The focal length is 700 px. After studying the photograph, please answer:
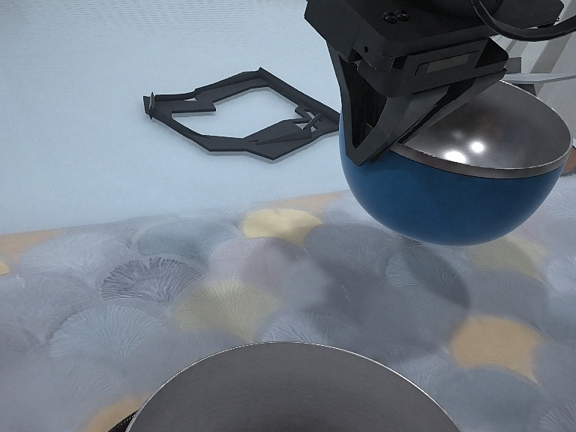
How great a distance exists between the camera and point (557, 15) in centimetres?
29.6

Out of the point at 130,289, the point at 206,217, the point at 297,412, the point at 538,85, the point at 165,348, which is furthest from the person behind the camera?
the point at 538,85

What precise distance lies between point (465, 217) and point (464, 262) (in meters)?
0.119

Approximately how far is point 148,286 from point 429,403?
0.194 meters

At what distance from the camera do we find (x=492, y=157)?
422 millimetres

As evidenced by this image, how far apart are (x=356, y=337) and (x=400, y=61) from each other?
175mm

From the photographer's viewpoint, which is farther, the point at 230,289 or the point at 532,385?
the point at 230,289

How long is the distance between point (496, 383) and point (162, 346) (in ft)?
0.573

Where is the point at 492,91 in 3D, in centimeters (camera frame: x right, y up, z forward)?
(12.3, 7.5, 42.2)

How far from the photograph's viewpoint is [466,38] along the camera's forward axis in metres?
0.270

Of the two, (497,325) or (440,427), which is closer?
(440,427)

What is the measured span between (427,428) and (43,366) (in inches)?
7.39

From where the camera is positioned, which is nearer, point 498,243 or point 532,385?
point 532,385

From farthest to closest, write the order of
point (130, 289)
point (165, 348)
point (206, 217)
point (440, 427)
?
point (206, 217) → point (130, 289) → point (165, 348) → point (440, 427)

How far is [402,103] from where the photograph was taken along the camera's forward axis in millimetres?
285

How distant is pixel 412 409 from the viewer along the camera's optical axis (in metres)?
0.268

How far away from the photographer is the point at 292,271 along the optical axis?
1.397ft

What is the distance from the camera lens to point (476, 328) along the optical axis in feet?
1.316

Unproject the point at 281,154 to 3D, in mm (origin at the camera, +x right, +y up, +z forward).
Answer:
(-5, 47, 538)

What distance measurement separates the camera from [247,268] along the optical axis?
1.387 ft

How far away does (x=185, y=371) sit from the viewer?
257mm

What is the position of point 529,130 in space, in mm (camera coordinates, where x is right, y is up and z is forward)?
(141, 50, 409)

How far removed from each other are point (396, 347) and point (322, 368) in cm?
10.9
